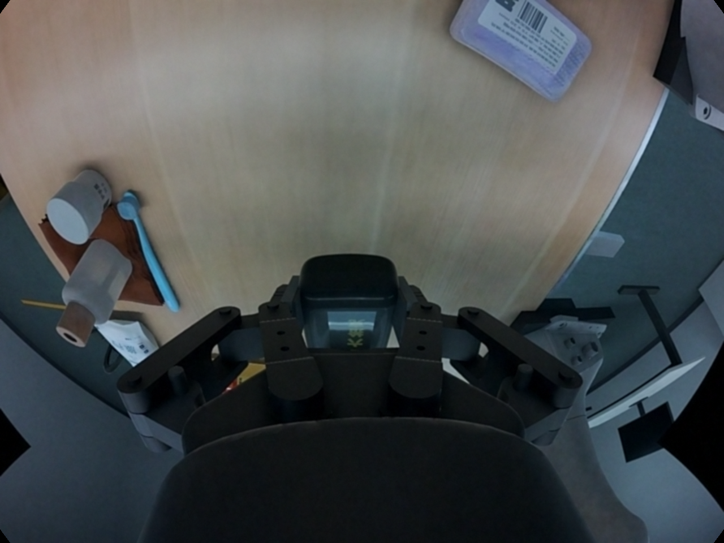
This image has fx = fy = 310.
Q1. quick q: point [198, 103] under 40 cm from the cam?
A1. yes

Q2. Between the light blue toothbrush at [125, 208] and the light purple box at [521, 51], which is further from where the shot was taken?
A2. The light blue toothbrush, it's more distant.

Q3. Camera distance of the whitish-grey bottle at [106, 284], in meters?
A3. Around 0.236 m.

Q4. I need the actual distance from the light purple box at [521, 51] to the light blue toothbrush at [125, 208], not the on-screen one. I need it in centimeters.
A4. Just about 32.6 cm.

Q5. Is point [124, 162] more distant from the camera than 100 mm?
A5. yes

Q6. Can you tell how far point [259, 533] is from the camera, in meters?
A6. The depth is 0.018 m.

